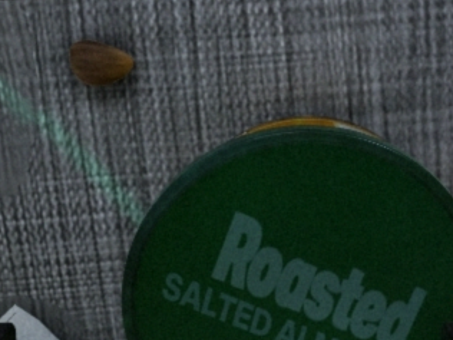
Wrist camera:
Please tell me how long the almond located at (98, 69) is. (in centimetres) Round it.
2
